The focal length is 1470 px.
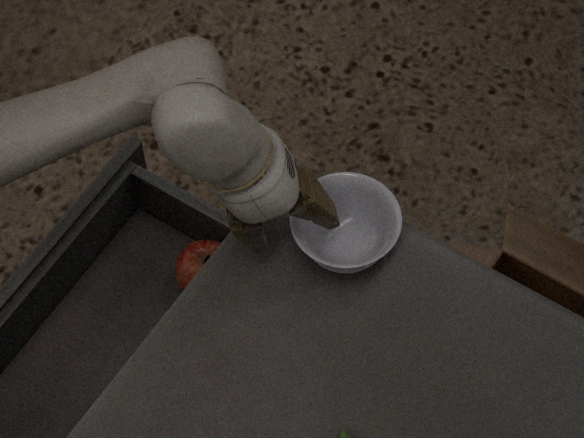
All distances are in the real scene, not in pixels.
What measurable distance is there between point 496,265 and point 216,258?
719mm

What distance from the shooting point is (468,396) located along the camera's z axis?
5.147 ft

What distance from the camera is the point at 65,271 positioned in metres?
1.866

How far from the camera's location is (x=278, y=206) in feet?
4.867

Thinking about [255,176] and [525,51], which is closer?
[255,176]

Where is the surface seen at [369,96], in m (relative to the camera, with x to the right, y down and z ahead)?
(0.145, -0.229, 2.749)

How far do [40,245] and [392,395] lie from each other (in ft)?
1.707

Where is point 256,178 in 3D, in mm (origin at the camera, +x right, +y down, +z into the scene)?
(-35, -40, 1450)

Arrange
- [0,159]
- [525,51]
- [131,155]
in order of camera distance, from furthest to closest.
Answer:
[525,51], [131,155], [0,159]

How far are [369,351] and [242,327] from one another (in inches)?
5.61

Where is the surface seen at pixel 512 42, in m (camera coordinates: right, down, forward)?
(0.421, -0.337, 2.808)

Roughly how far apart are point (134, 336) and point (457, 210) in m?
0.909

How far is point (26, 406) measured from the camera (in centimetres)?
182.1

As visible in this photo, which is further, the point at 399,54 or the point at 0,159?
the point at 399,54

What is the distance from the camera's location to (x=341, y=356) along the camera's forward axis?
1.597 meters

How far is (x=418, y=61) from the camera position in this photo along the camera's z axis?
9.146ft

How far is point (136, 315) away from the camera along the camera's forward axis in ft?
6.180

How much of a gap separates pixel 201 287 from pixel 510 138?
1183 mm

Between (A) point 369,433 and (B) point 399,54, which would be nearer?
(A) point 369,433

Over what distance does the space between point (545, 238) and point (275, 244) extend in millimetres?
730

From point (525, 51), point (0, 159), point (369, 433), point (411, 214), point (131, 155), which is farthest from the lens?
point (525, 51)

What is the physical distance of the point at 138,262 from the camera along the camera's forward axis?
1.925 metres

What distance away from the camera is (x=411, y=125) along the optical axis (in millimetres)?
2712
